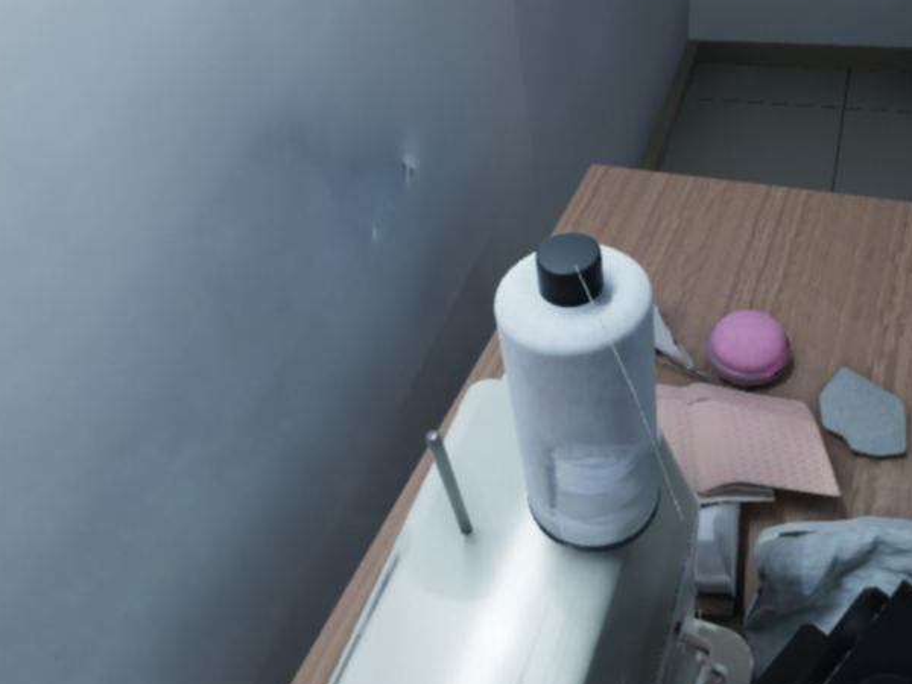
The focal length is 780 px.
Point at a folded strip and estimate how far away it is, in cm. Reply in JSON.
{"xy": [750, 496], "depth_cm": 54.4}
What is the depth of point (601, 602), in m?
0.28
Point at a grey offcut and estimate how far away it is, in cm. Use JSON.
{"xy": [848, 399], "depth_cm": 61.1}
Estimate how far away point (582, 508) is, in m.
0.26
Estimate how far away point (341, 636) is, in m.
0.56
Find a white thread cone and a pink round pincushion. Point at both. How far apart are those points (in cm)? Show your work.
White thread cone: pixel (575, 458), depth ≈ 24.3 cm
Pink round pincushion: pixel (754, 359), depth ≈ 62.2 cm
Gap across the image ≈ 18.5 cm
Depth gap = 62.2 − 24.3 = 37.9 cm
Distance = √(gap across the image² + depth gap²) = √(18.5² + 37.9²) = 42.2 cm
